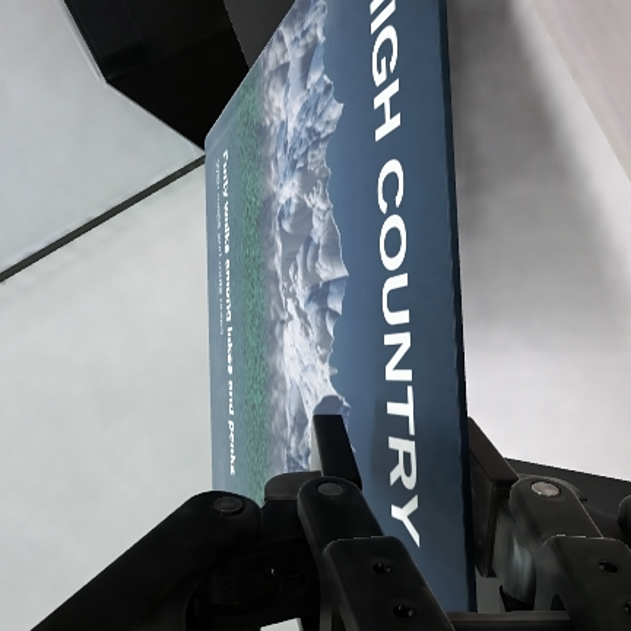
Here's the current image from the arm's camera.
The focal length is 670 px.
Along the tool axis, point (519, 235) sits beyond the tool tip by 2.1 inches.
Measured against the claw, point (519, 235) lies right.
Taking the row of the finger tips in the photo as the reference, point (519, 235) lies above it.
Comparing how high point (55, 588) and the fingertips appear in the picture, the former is lower.
